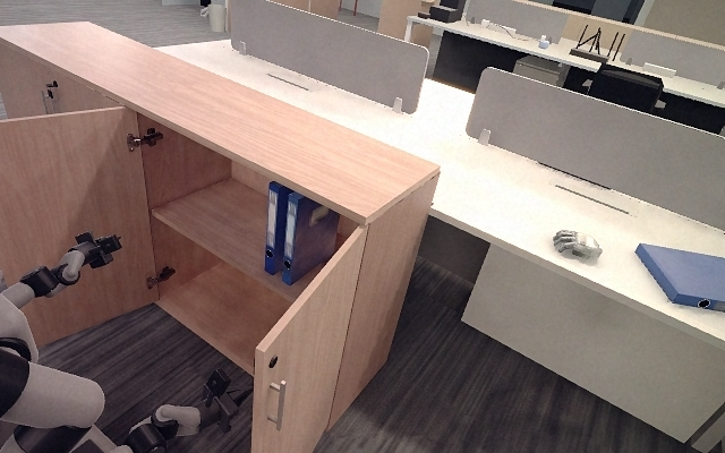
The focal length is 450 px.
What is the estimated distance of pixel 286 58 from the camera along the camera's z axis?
2.339 m

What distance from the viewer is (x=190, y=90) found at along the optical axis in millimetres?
1530

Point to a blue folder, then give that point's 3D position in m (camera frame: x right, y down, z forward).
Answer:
(672, 274), at (0.856, 0.133, 1.248)

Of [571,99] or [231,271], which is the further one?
[231,271]

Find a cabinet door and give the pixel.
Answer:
(304, 335)

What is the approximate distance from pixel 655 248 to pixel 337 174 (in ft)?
3.215

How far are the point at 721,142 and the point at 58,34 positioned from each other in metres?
2.463

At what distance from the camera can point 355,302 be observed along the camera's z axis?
1216 mm

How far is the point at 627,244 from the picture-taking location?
1.423m

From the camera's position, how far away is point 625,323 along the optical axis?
1656 mm

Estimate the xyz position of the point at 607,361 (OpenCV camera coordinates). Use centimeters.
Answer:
(95.3, 52.6, 175.5)

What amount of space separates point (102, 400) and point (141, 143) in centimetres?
95.3

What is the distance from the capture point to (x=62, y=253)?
57.94 inches

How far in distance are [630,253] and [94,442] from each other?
161.9cm

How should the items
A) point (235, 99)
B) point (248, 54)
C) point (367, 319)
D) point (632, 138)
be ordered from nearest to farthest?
point (367, 319)
point (235, 99)
point (632, 138)
point (248, 54)

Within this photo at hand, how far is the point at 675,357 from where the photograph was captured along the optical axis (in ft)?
5.265

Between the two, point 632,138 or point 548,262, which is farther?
point 632,138

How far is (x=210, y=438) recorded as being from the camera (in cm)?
145.9

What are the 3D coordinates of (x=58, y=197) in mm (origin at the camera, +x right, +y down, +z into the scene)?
(-926, -88, 1376)
